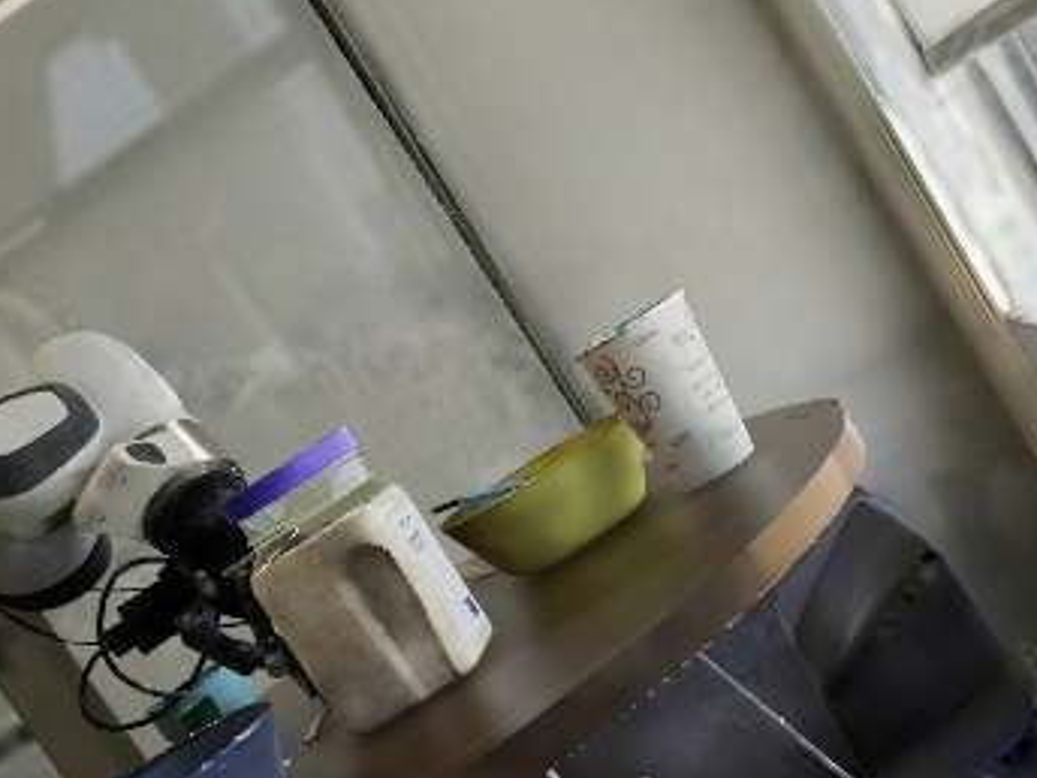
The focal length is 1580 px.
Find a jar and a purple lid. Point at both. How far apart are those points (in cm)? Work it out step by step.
Jar: pixel (408, 598), depth ≈ 96.5 cm
Purple lid: pixel (254, 499), depth ≈ 95.4 cm
Offset across the image ≈ 11.0 cm
Depth offset = 96.5 - 95.4 = 1.1 cm
Distance = √(offset across the image² + depth offset²) = √(11.0² + 1.1²) = 11.1 cm
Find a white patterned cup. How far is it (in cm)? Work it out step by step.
Position in the image: (661, 381)
Edges: (627, 323), (720, 472)
Size in the image = √((720 - 627)² + (472 - 323)²) = 176 px
Actual size ≈ 12.4 cm
Depth = focal length × actual size / size in the image = 1580 × 12.4 / 176 = 111.3 cm
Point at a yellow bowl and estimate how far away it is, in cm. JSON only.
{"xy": [565, 508], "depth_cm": 113.6}
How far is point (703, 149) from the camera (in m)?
2.525
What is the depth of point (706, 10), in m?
2.488
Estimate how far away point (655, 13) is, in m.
2.490
